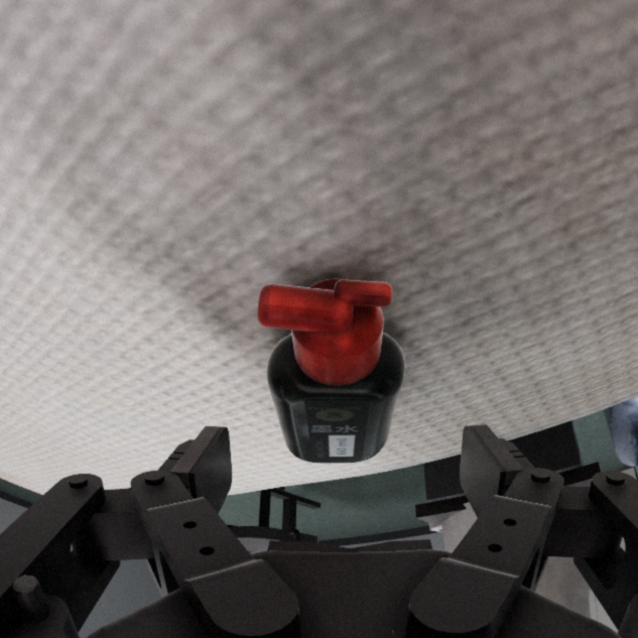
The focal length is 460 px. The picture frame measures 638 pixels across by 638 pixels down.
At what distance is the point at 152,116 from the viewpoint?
4.03 inches

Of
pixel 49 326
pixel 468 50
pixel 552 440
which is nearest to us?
pixel 468 50

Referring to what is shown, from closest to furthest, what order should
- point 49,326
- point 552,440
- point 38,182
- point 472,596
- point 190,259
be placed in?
point 472,596 → point 38,182 → point 190,259 → point 49,326 → point 552,440

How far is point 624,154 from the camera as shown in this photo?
10.3cm

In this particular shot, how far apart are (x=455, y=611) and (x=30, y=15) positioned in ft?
0.46

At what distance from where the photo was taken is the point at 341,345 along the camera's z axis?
13.2 cm

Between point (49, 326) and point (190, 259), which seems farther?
point (49, 326)

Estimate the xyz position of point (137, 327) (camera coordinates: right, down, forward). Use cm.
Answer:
(-7.2, 0.3, 17.5)

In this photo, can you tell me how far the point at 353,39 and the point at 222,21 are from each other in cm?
2.9

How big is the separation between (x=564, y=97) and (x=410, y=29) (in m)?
0.04

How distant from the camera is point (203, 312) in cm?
16.7

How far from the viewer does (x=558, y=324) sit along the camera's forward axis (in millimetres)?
164

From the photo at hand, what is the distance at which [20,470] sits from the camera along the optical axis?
385mm

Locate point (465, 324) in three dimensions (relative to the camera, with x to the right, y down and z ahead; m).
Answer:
(0.054, 0.002, 0.167)

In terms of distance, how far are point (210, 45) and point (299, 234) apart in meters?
0.06

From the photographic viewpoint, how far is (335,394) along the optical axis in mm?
154

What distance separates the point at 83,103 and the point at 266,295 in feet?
0.23

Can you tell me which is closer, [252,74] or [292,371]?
[252,74]

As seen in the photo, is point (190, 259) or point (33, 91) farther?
point (190, 259)

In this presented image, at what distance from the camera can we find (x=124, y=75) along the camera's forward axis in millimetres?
93

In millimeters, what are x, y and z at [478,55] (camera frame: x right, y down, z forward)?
(35, -59, 88)

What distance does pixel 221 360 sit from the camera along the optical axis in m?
0.19

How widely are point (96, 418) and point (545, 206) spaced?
10.14 inches
